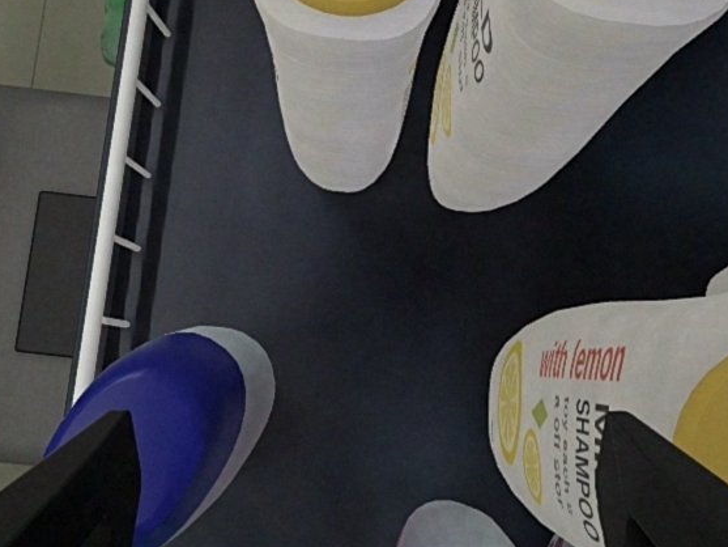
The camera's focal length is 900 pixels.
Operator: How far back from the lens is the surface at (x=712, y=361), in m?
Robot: It's roughly 0.151 m from the lens.
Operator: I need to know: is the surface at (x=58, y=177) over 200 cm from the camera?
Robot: no
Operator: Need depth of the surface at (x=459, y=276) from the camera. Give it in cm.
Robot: Roughly 36.8 cm from the viewpoint.
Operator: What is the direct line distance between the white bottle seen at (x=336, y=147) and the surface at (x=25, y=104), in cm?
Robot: 97.2 cm
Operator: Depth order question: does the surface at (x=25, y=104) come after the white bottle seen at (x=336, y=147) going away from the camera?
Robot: yes
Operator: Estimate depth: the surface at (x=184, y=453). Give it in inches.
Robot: 7.8 in or so.
